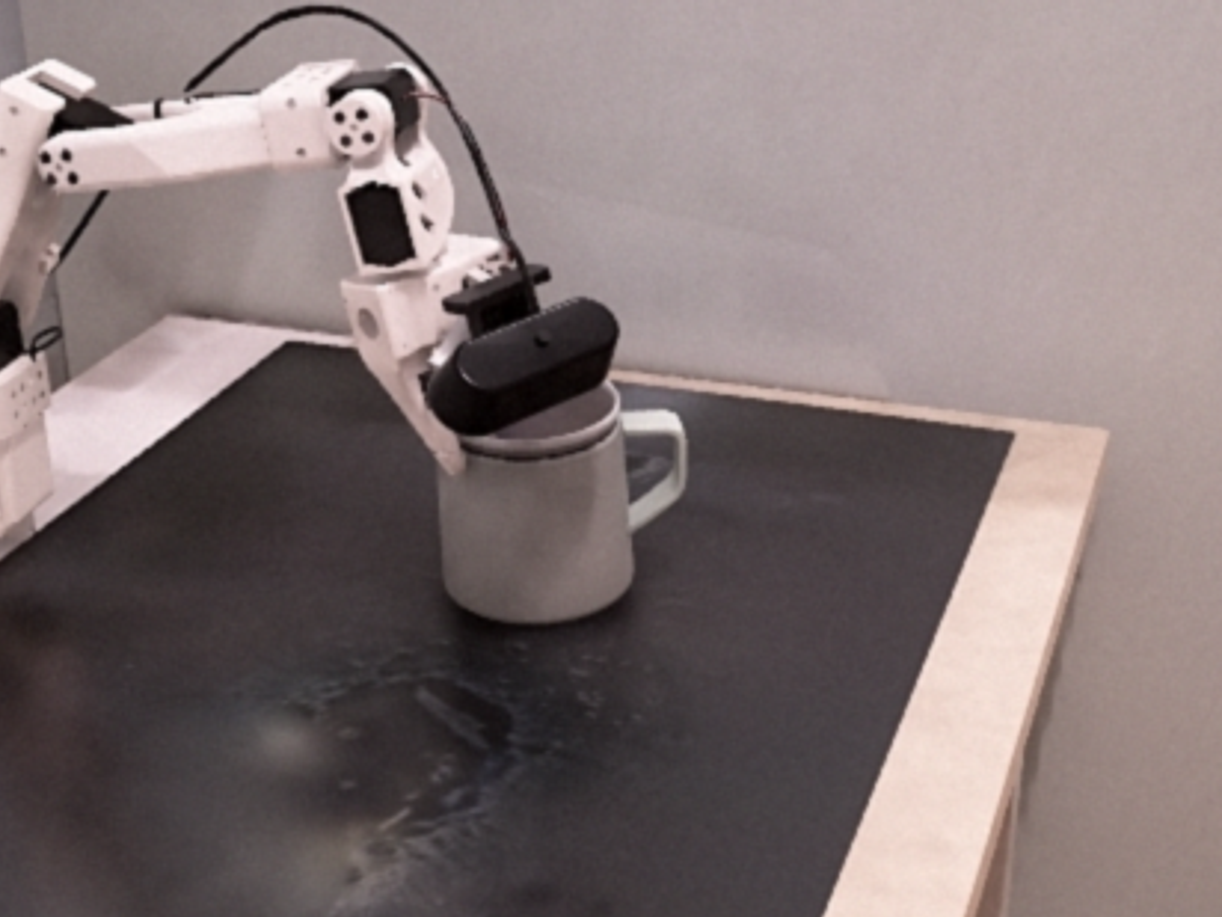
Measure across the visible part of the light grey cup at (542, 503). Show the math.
Real span ≈ 11.3 cm
Edge pixels: (439, 510), (678, 495)
Span in pixels = √((678 − 439)² + (510 − 495)²) = 239 px
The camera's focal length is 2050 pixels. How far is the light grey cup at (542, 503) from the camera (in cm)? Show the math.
Distance from the camera = focal length × real span / span in pixels = 2050 × 11.3 / 239 = 96.9 cm
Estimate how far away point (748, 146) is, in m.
1.180
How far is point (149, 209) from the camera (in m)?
1.289
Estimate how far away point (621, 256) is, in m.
1.228
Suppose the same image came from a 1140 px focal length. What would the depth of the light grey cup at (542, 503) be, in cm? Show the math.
Distance from the camera = focal length × real span / span in pixels = 1140 × 11.3 / 239 = 53.9 cm
